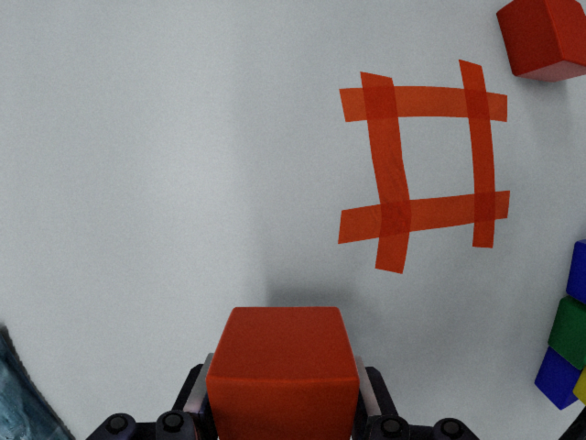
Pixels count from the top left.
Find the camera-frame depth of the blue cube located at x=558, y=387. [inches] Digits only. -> 6.0
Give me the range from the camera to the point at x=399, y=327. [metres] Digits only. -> 0.168
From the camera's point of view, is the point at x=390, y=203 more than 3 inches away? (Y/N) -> Y
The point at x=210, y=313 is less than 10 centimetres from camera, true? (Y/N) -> N
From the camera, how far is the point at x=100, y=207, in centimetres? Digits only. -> 15.2
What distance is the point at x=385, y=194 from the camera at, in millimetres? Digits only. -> 152
